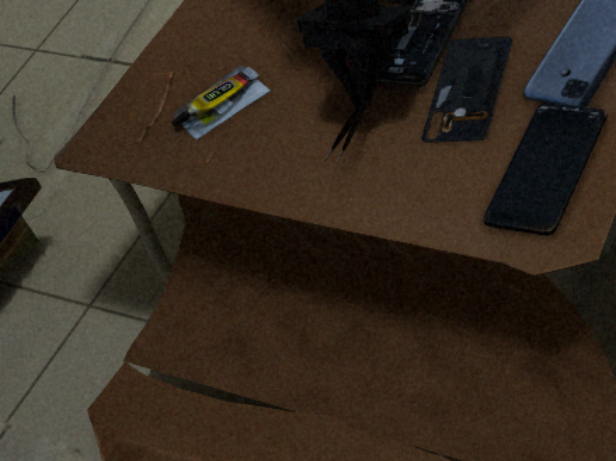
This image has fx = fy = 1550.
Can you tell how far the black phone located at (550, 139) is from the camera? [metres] 1.5 m
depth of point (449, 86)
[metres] 1.6 m
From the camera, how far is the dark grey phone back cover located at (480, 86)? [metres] 1.6 m
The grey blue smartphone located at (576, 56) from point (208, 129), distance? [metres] 0.4 m
